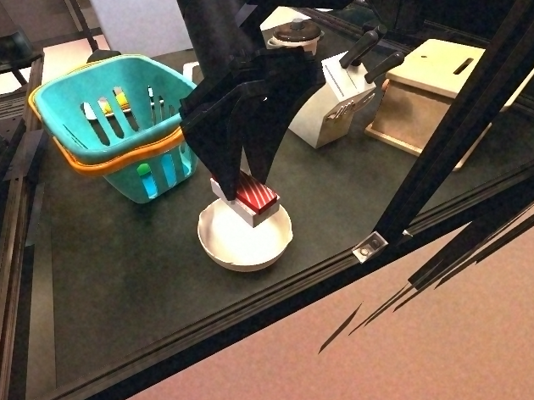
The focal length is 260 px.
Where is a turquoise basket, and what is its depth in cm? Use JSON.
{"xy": [127, 152], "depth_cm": 28.9}
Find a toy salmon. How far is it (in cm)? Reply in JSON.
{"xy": [255, 192], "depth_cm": 24.9}
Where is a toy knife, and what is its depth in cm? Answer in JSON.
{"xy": [395, 62], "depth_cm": 32.4}
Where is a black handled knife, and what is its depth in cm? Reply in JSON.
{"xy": [365, 39], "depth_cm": 32.5}
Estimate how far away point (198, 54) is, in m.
0.209
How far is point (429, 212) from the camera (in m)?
0.330
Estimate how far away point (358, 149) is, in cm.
44.0
